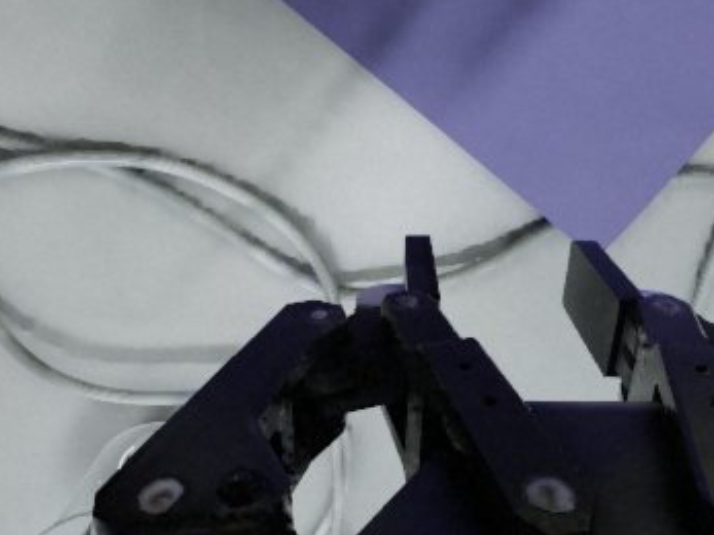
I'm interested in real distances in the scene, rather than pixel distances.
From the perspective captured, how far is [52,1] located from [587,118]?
0.262m

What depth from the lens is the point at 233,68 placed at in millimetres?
284

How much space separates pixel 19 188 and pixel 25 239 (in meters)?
0.030

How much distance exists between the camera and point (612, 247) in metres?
0.320

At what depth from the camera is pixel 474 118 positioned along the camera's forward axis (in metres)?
0.285

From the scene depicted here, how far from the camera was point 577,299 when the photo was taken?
0.155m

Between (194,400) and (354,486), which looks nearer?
(194,400)

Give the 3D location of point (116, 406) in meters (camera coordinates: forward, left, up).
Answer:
(0.382, 0.146, -0.084)

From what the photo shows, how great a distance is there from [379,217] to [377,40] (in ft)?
0.305

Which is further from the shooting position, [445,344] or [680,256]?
[680,256]

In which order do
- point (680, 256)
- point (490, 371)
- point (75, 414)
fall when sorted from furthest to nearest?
point (75, 414)
point (680, 256)
point (490, 371)

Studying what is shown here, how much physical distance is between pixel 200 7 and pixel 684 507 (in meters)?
0.275

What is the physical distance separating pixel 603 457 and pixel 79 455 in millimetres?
391

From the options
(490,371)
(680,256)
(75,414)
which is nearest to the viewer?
(490,371)

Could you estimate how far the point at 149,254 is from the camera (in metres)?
0.332

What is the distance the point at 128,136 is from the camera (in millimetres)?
302

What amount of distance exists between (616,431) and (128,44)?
0.906ft

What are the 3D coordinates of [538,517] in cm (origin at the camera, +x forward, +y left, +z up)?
(6.8, -2.1, -2.9)

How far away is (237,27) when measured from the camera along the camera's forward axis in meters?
0.275

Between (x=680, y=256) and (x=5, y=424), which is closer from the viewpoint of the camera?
(x=680, y=256)

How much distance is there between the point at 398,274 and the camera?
0.333 m

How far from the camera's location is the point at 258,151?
30.3cm

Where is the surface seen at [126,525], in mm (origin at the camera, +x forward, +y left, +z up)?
(74, 27, -30)
